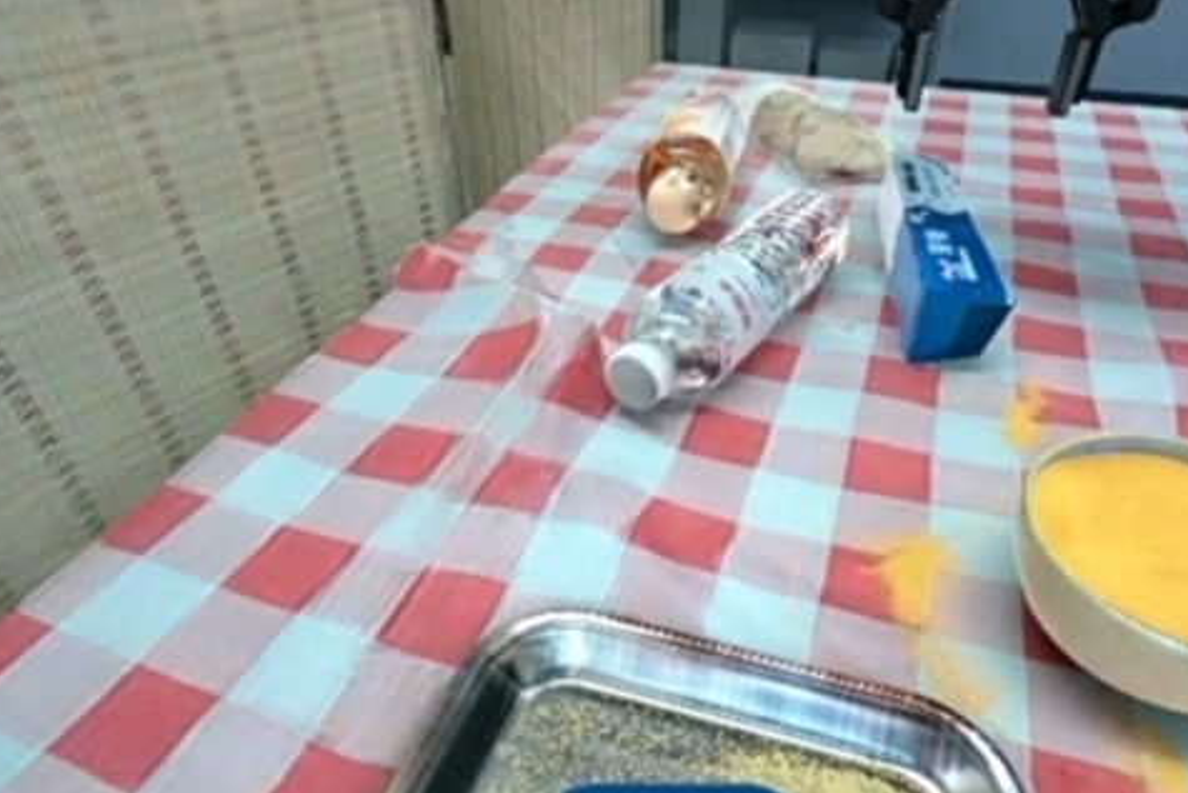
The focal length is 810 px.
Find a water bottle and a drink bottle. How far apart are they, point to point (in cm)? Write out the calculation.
Water bottle: at (704, 326), depth: about 38.5 cm
Drink bottle: at (689, 138), depth: about 54.5 cm
Gap in the image plane: about 16.0 cm
Depth gap = 54.5 - 38.5 = 16.0 cm
Straight-line distance = sqrt(gap in the image plane^2 + depth gap^2) = sqrt(16.0^2 + 16.0^2) = 22.6 cm
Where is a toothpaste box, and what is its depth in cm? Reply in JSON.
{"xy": [926, 198], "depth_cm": 51.4}
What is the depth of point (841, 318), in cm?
48.9
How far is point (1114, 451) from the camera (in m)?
0.314
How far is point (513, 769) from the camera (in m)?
0.260
